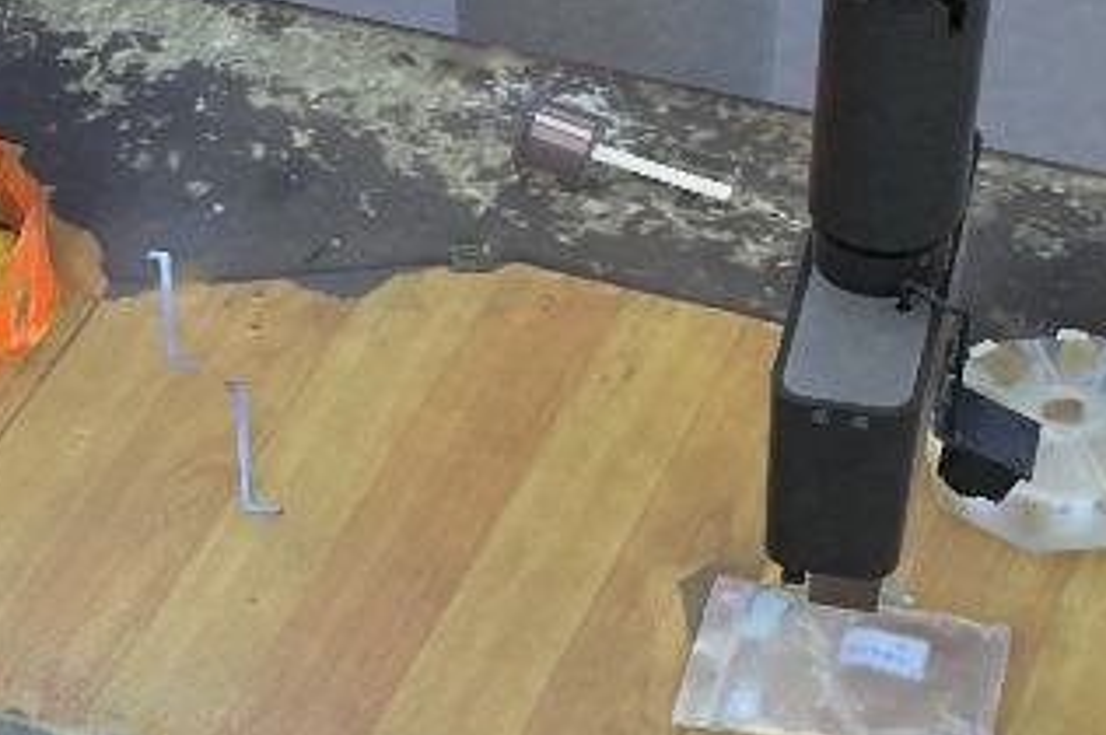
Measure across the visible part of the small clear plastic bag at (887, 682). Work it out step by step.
Physical span ≈ 10.8 cm
Edge pixels: (693, 650), (996, 701)
Apparent span = √((996 − 693)² + (701 − 650)²) = 307 px
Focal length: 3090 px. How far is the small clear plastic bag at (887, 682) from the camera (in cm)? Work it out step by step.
Distance from the camera = focal length × physical span ÷ apparent span = 3090 × 10.8 ÷ 307 = 108.7 cm
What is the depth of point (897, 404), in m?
0.922
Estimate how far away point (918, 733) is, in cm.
108.4
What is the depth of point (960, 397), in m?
1.010
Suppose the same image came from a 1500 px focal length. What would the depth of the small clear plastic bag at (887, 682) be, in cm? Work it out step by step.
Distance from the camera = focal length × physical span ÷ apparent span = 1500 × 10.8 ÷ 307 = 52.8 cm
